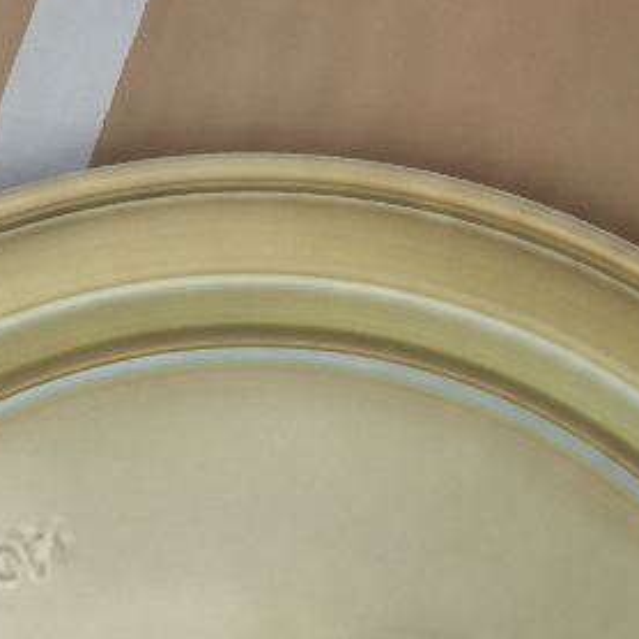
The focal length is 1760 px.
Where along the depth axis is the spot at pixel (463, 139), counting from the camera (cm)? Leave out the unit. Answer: 19.2
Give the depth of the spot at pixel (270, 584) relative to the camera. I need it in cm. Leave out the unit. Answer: 17.6
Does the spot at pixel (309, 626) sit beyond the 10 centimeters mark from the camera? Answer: yes
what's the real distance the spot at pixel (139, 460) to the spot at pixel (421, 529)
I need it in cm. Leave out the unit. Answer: 3.0
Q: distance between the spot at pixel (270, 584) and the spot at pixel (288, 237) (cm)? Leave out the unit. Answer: 3.6
